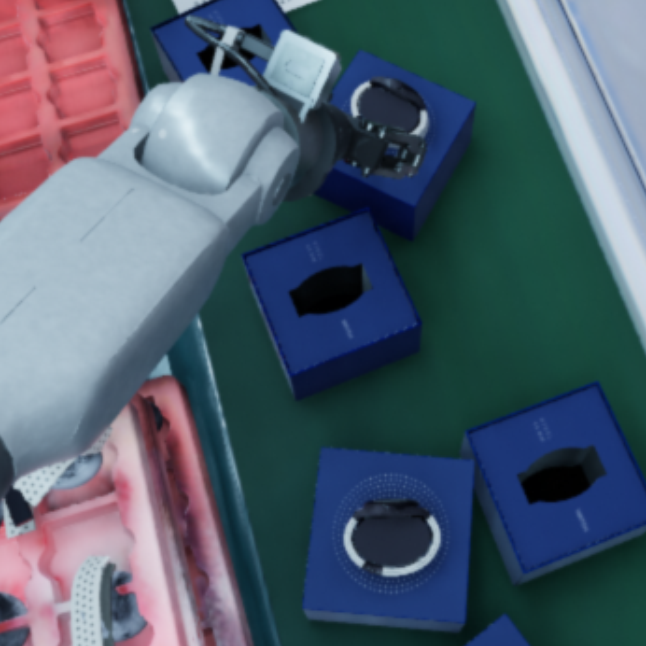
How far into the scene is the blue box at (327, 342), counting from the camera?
95.0 cm.
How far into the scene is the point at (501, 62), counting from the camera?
112.1 cm.
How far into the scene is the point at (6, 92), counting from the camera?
112.6 cm.
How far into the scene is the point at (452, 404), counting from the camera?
99.9 cm.
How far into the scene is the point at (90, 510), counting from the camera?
86.6 cm.
